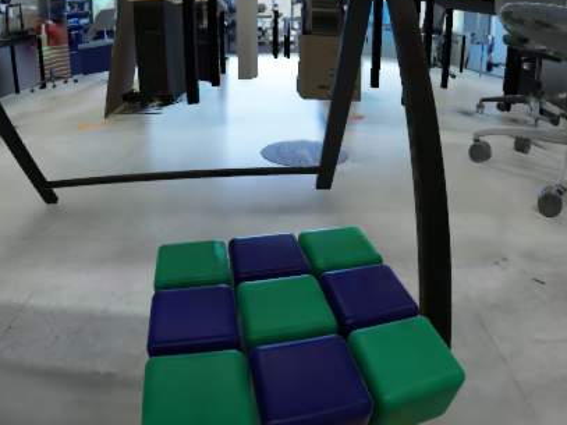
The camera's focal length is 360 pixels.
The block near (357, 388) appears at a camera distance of 6.7 inches.
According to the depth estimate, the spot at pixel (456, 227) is 23.9 inches from the camera.
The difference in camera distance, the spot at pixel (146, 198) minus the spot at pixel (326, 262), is 16.8 inches.
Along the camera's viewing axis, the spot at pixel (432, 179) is 12.7 inches out.
